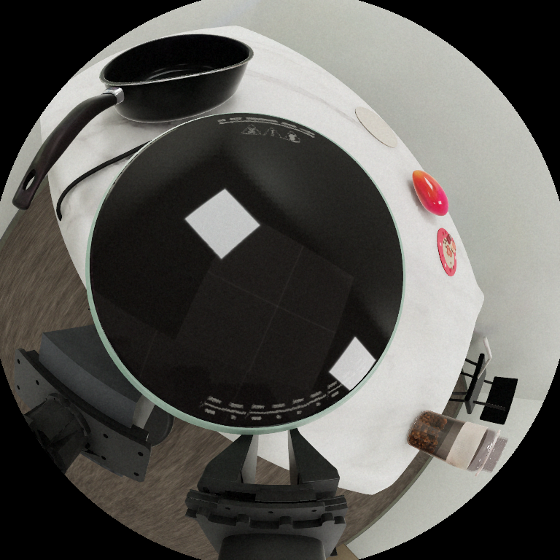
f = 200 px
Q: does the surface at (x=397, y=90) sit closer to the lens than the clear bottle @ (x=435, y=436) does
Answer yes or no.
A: no
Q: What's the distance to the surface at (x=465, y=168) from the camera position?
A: 62.8 cm
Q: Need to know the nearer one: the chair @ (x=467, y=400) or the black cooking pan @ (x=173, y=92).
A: the black cooking pan
